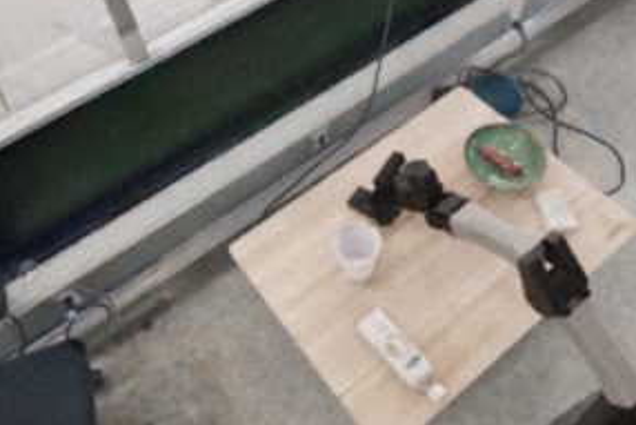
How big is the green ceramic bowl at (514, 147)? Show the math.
Actual span ≈ 19.7 cm
Edges: (464, 155), (547, 155)
Span in the image = 547 - 464 = 83 px
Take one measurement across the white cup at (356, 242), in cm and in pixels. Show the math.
Actual span ≈ 12.9 cm
Edges: (356, 222), (356, 279)
Span in the image = 279 - 222 = 57 px
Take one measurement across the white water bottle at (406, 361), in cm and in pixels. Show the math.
Actual span ≈ 19.1 cm
Edges: (366, 316), (431, 388)
Span in the image = sqrt((431 - 366)^2 + (388 - 316)^2) = 97 px
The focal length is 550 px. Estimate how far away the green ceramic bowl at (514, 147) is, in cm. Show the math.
Distance from the camera = focal length * actual span / span in the image = 550 * 19.7 / 83 = 130.5 cm
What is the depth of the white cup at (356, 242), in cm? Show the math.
Distance from the camera = focal length * actual span / span in the image = 550 * 12.9 / 57 = 124.5 cm
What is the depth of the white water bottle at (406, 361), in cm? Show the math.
Distance from the camera = focal length * actual span / span in the image = 550 * 19.1 / 97 = 108.3 cm
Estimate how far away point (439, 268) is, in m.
1.267
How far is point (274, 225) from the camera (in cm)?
136.7
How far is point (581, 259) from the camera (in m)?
1.246
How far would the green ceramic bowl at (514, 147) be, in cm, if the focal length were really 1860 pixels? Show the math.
Distance from the camera = focal length * actual span / span in the image = 1860 * 19.7 / 83 = 441.5 cm
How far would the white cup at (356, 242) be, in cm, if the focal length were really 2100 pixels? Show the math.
Distance from the camera = focal length * actual span / span in the image = 2100 * 12.9 / 57 = 475.3 cm
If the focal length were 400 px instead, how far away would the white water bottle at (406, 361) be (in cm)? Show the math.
Distance from the camera = focal length * actual span / span in the image = 400 * 19.1 / 97 = 78.8 cm
